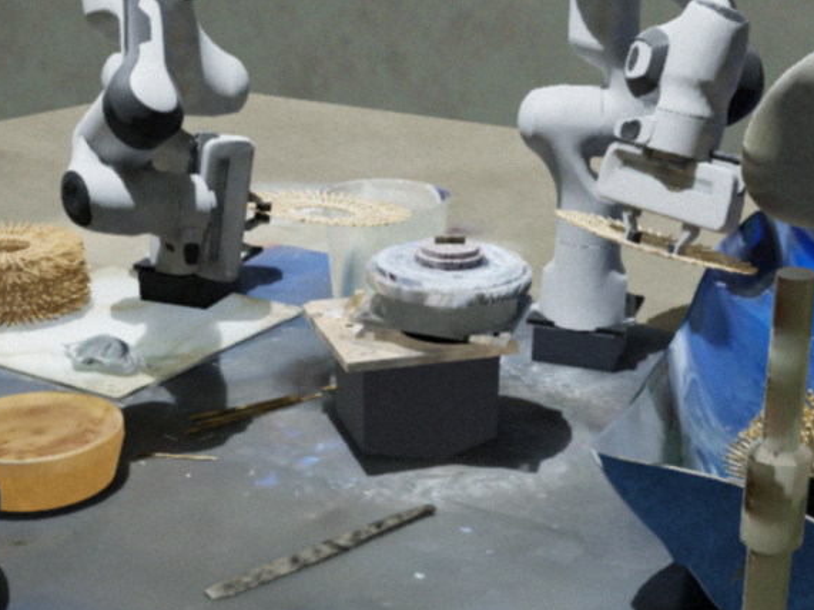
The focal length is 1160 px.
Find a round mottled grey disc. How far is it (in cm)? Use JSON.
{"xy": [454, 290], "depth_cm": 155.0}
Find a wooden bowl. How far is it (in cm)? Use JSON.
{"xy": [10, 433], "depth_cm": 154.5}
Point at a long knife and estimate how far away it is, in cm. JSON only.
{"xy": [290, 562], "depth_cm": 140.2}
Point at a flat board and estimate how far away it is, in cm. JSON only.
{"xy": [399, 351], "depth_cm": 159.1}
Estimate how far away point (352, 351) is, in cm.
158.5
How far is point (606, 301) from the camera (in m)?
1.968
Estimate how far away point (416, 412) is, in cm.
164.4
